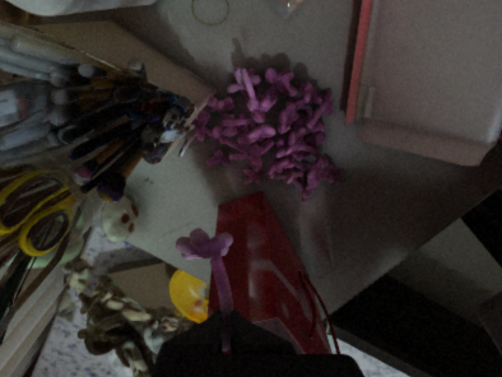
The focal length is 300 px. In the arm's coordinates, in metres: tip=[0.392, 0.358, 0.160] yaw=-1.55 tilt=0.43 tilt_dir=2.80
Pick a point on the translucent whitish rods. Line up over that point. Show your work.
Translucent whitish rods: at (36, 51)
Where the gripper would land: (254, 156)
Offset right in the image ≈ -0.160 m
Offset up in the image ≈ 0.136 m
Image right, in the arm's axes = (cos(yaw), sin(yaw)) = (cos(-1.55), sin(-1.55)) = (0.021, -1.000)
Image up, in the arm's axes = (-sin(yaw), cos(yaw)) = (1.000, 0.021)
Move = offset right * image right + offset up * image up = -0.160 * (0.021, -1.000) + 0.136 * (1.000, 0.021) = (0.133, 0.163) m
Goal = tip + move = (0.392, 0.358) + (0.133, 0.163) = (0.525, 0.521) m
Distance to move = sqrt(0.133^2 + 0.163^2) = 0.210 m
Lined up to begin with (within 0.02 m)? 0.210 >= 0.02, so no
